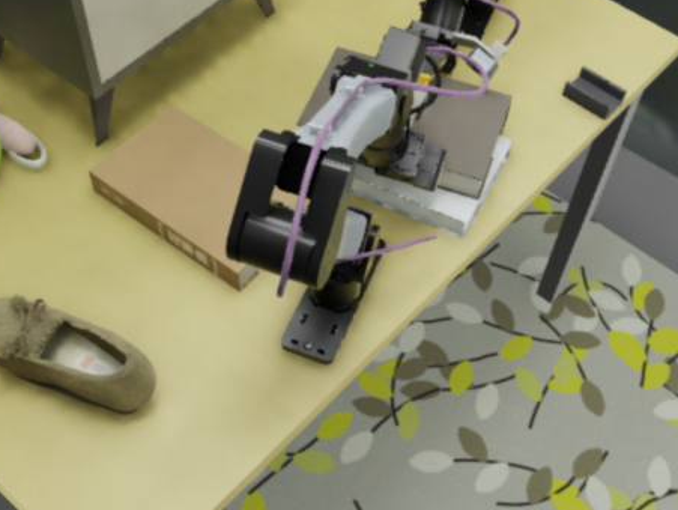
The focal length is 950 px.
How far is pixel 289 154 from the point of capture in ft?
2.85

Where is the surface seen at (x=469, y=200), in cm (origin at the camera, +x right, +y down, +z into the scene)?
(17.6, -7.3, 127.9)

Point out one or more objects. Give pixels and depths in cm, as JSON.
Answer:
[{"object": "dark grey cradle", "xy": [602, 104], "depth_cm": 140.9}, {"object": "brown shoe", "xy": [69, 355], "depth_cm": 112.9}]

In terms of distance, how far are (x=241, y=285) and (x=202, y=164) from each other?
0.18m

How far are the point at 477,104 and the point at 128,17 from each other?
1.577 ft

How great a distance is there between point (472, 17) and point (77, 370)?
0.86 m

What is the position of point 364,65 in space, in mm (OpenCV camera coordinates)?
(28, -204, 1028)

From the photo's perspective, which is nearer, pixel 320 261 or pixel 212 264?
pixel 320 261

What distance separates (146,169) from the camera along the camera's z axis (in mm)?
1286

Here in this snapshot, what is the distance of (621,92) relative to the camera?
4.683 ft

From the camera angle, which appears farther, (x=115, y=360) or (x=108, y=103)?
(x=108, y=103)

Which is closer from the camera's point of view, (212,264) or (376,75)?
(376,75)

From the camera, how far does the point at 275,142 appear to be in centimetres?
84.9

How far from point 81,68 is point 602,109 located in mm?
745

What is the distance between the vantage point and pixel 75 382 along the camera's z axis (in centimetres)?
106.6

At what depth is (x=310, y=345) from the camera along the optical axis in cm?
116.1

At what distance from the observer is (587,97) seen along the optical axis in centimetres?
142.1

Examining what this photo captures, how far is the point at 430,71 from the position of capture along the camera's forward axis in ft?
4.20
